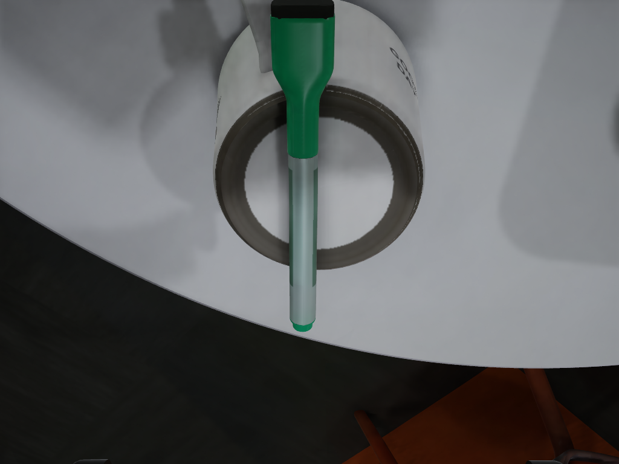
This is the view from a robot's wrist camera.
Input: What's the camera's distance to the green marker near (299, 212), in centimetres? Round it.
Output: About 19 centimetres from the camera.
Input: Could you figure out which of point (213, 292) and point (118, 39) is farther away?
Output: Farther: point (213, 292)
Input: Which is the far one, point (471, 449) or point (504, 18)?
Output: Probably point (471, 449).
